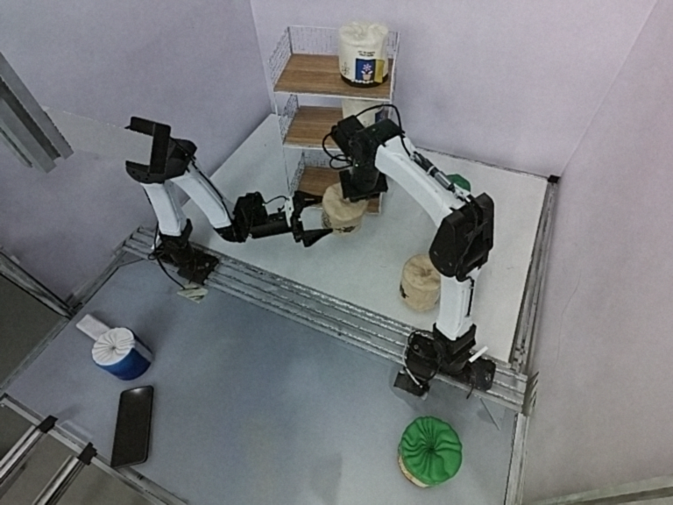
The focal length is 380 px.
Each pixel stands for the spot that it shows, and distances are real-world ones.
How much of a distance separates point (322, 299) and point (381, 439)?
1.241ft

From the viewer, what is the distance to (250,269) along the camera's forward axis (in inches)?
46.43

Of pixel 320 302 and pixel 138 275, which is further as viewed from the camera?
pixel 138 275

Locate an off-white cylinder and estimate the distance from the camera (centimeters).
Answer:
(356, 70), 91.8 centimeters

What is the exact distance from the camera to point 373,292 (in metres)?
1.08

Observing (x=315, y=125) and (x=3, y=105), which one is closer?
(x=3, y=105)

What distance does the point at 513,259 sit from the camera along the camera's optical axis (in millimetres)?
1126

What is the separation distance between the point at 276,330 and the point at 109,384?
0.43 m

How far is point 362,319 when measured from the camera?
102.6 cm

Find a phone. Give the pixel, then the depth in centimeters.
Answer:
(140,418), 89.3 centimeters

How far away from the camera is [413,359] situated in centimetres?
92.8

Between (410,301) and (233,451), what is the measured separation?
549 millimetres

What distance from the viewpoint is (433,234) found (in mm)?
1195

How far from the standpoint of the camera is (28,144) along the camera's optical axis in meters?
0.30

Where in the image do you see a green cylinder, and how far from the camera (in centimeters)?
(435, 447), 74.0 centimeters

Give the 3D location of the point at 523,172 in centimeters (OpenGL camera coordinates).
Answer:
(66.7, 28.6, -136.8)

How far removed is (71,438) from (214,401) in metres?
0.34

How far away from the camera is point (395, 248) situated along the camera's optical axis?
46.02 inches

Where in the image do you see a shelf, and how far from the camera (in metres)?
(321, 78), 0.987 metres

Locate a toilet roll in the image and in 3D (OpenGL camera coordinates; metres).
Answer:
(126, 350), at (-0.489, -0.228, -0.895)

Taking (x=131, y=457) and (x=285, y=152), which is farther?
(x=285, y=152)

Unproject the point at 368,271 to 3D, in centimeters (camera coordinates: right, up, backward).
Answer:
(9.4, -5.5, -112.3)
